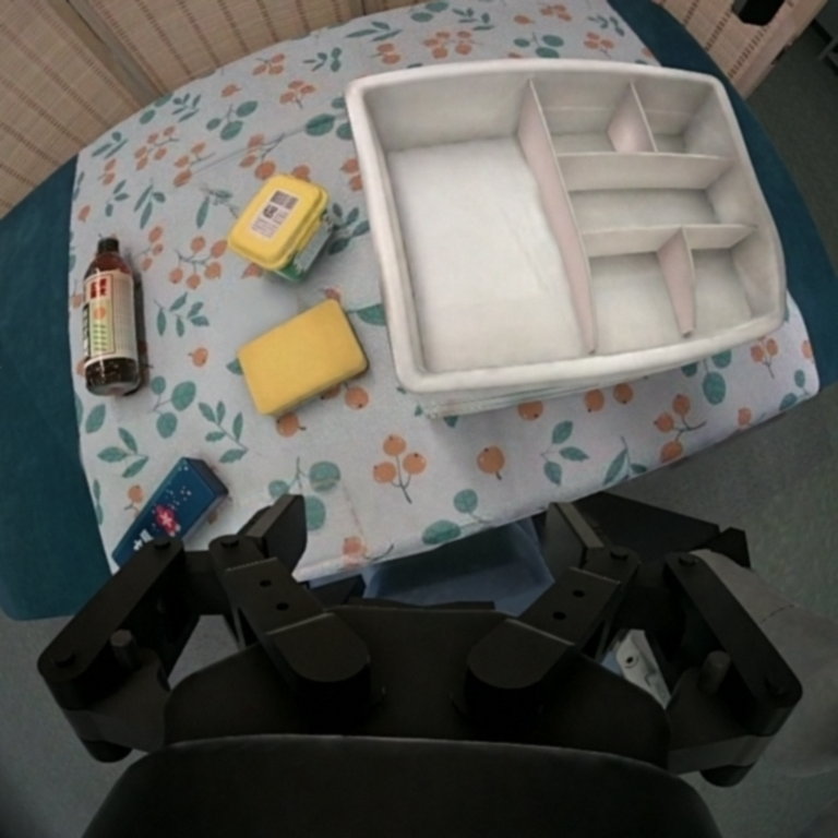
### narrower than 0.055 m, the yellow sponge at <302, 367>? Return JSON.
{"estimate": false}

### Estimate depth: the yellow sponge at <302, 367>. Give it in m. No need to be exact. Return JSON.
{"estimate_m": 0.37}

### How far into the scene is the white drawer organizer at <542, 165>, counting from the camera in m? No need to be exact. Return JSON.
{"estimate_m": 0.18}

### Length of the straight line joining the brown bottle at <111, 296> and the white drawer organizer at <542, 165> in m? No need to be exact. Return JSON.
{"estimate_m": 0.44}

